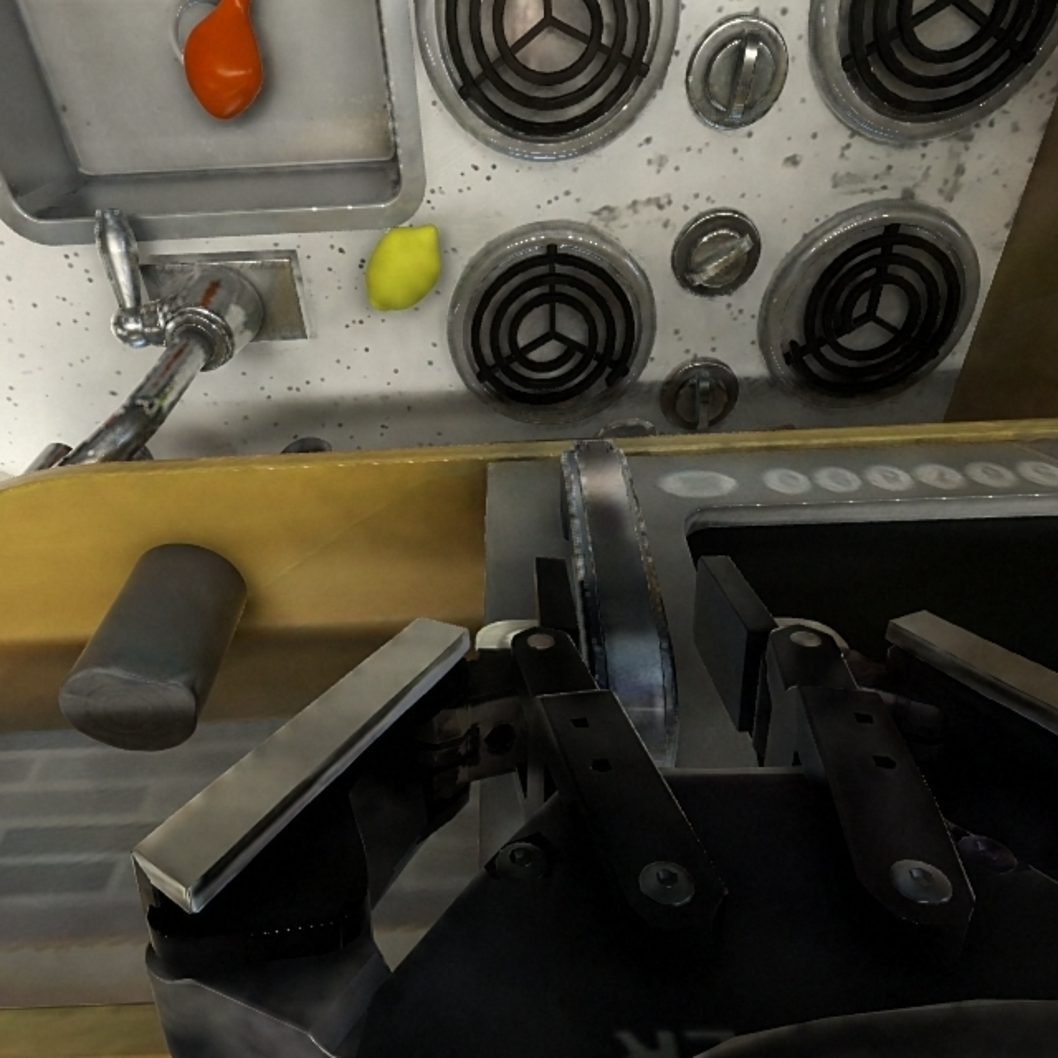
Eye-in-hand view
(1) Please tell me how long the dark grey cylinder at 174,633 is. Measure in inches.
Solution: 2.9 in
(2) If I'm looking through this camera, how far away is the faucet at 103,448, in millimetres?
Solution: 329 mm
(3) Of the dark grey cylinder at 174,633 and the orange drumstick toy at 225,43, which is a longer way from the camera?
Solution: the orange drumstick toy
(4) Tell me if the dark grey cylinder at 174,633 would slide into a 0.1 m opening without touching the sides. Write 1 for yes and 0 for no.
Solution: 1
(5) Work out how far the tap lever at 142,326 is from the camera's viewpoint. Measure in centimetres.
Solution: 42.8 cm
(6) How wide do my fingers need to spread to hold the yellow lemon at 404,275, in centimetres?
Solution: 4.3 cm
